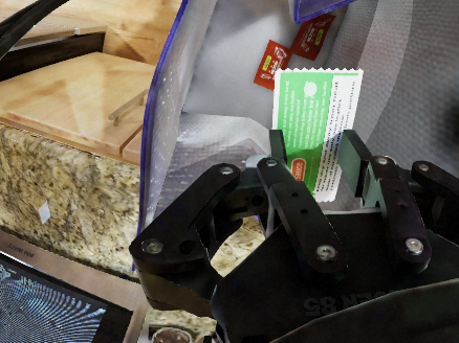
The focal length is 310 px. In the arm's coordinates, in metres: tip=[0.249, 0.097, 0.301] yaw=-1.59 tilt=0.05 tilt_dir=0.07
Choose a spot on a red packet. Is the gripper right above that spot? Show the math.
Red packet: at (271, 62)
Going straight down, the gripper lands at: (274, 61)
Offset right in the image ≈ -0.005 m
Offset up in the image ≈ -0.002 m
Image right, in the arm's axes = (cos(yaw), sin(yaw)) = (cos(-1.59), sin(-1.59)) = (-0.019, -1.000)
Image up, in the arm's axes = (-sin(yaw), cos(yaw)) = (1.000, -0.019)
Move = offset right * image right + offset up * image up = -0.005 * (-0.019, -1.000) + (-0.002) * (1.000, -0.019) = (-0.002, 0.005) m
Goal = tip + move = (0.249, 0.097) + (-0.002, 0.005) = (0.247, 0.102) m
Distance to move = sqrt((-0.002)^2 + 0.005^2) = 0.005 m
Lined up (within 0.02 m)? 0.005 < 0.02, so yes
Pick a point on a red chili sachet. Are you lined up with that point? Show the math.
Red chili sachet: at (308, 42)
Going straight down, the gripper lands at: (274, 61)
Offset right in the image ≈ 0.056 m
Offset up in the image ≈ 0.032 m
Image right, in the arm's axes = (cos(yaw), sin(yaw)) = (cos(-1.59), sin(-1.59)) = (-0.019, -1.000)
Image up, in the arm's axes = (-sin(yaw), cos(yaw)) = (1.000, -0.019)
Move = offset right * image right + offset up * image up = 0.056 * (-0.019, -1.000) + 0.032 * (1.000, -0.019) = (0.031, -0.057) m
Goal = tip + move = (0.249, 0.097) + (0.031, -0.057) = (0.280, 0.040) m
Distance to move = sqrt(0.031^2 + (-0.057)^2) = 0.065 m
Lined up (within 0.02 m)? 0.065 >= 0.02, so no
